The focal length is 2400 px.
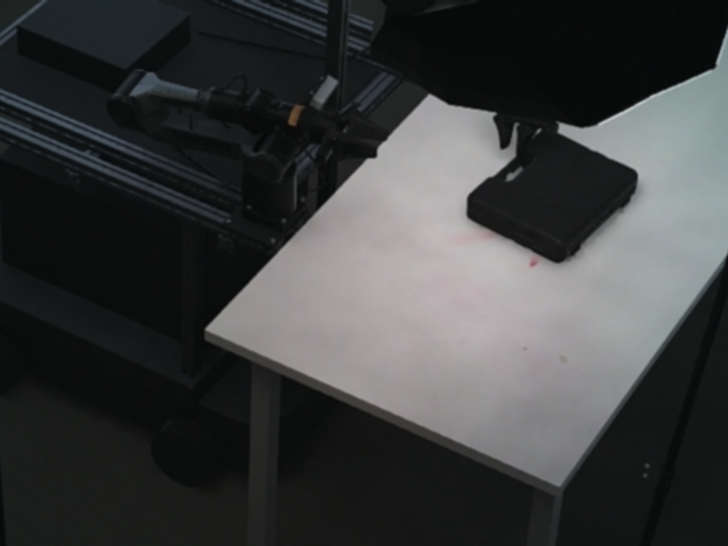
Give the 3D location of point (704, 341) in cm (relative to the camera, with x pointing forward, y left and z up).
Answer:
(327.8, -46.5, -9.4)

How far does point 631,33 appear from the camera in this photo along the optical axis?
329.1 centimetres

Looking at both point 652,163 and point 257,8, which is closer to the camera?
point 652,163

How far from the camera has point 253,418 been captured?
4389 mm

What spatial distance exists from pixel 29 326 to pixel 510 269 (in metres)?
1.13

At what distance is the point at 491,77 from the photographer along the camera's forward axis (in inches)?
133.78

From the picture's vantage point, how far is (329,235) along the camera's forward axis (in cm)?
436.2

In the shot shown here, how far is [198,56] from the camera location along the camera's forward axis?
478.8 centimetres

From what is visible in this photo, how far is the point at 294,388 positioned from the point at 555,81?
163.3cm

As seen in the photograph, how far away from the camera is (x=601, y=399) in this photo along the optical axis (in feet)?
13.39

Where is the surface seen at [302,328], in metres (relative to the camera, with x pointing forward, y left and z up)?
(4.176, 0.107, -0.096)

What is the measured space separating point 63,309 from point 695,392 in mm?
1913

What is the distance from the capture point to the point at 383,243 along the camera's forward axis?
4353 millimetres

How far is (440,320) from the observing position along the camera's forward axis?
13.810 feet

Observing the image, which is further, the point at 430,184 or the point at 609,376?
the point at 430,184

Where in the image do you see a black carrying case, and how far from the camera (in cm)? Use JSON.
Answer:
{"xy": [560, 169], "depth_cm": 444.4}

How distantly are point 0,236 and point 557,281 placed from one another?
4.477 feet

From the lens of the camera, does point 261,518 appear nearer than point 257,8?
Yes
